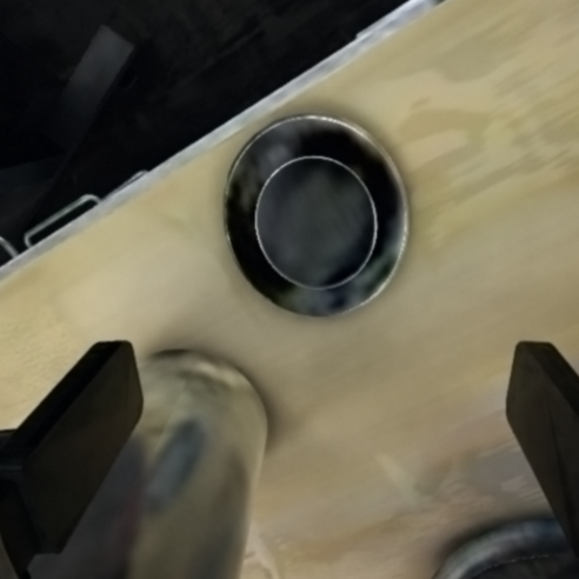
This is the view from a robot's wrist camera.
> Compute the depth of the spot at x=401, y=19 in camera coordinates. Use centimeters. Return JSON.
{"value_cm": 20.9}
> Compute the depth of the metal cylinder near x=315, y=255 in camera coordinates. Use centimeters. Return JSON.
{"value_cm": 20.7}
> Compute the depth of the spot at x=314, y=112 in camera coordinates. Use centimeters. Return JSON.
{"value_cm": 18.0}
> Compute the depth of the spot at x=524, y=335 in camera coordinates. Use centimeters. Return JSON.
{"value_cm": 22.0}
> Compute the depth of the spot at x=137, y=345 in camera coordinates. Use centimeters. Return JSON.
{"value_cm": 24.4}
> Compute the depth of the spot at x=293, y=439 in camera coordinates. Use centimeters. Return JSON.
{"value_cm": 26.1}
